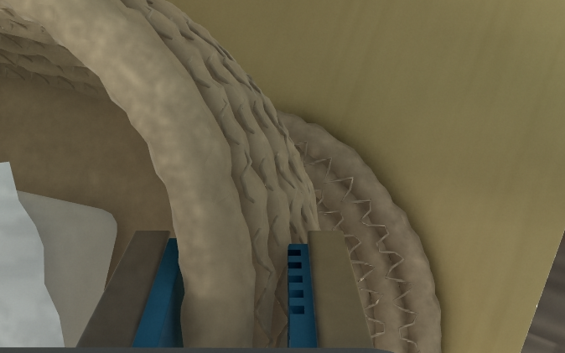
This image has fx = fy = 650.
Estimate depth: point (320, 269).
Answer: About 9.4 cm.
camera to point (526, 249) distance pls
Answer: About 18.2 cm.
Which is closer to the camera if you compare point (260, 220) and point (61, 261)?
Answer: Point (260, 220).
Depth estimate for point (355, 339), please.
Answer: About 7.9 cm.
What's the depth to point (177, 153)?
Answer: About 8.9 cm.
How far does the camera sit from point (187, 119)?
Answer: About 8.9 cm.
